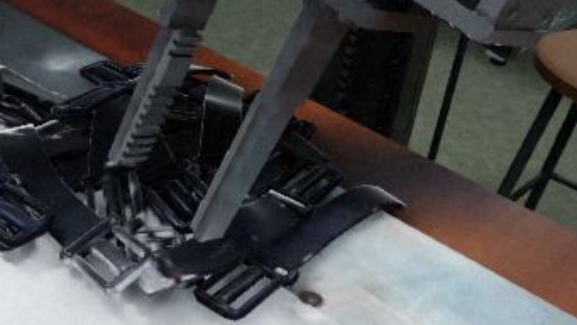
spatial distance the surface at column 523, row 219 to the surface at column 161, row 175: 189 mm
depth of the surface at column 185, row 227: 372 mm
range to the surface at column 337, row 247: 405 mm
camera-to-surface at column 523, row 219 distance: 462 mm
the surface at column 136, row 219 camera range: 370 mm
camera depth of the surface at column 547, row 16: 250 mm
